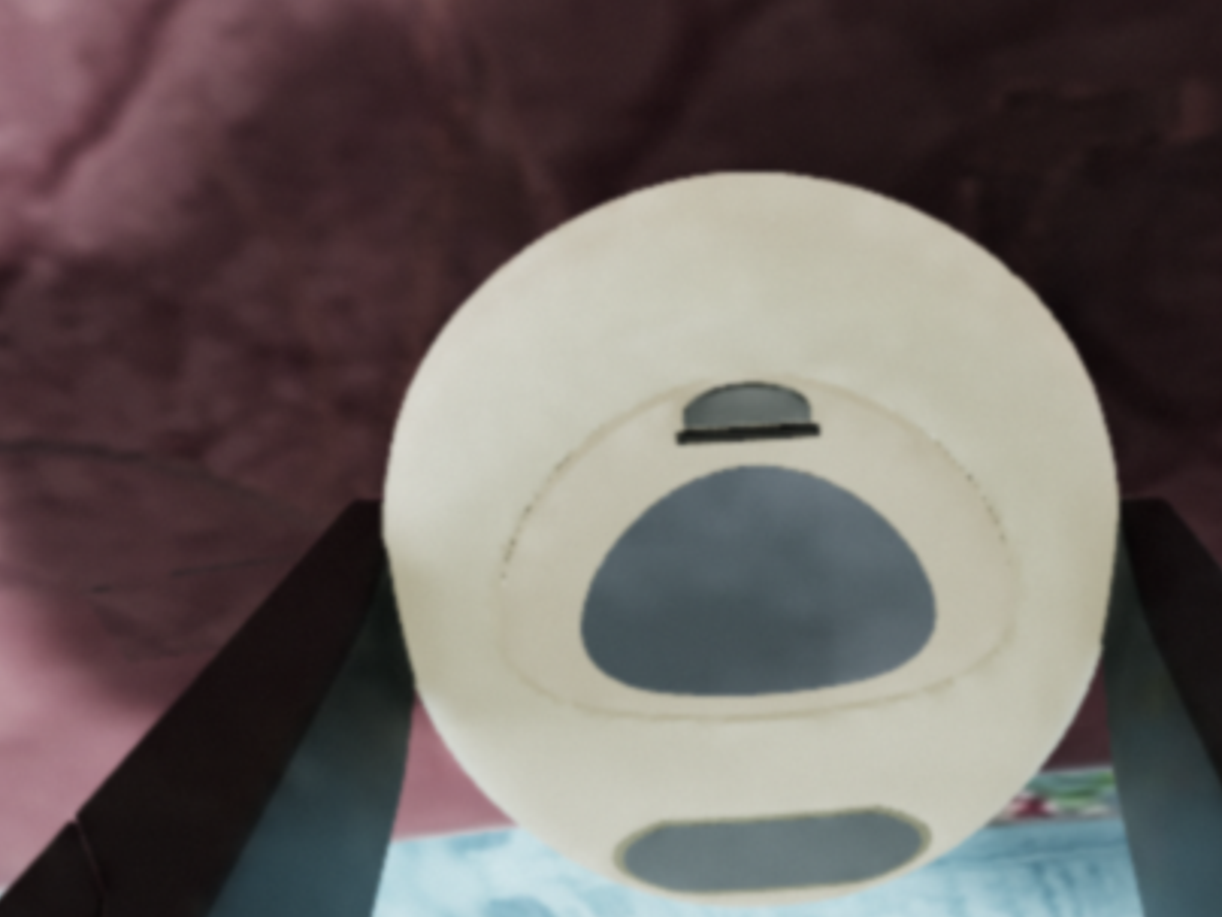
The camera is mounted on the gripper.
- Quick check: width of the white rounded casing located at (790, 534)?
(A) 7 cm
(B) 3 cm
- (B) 3 cm
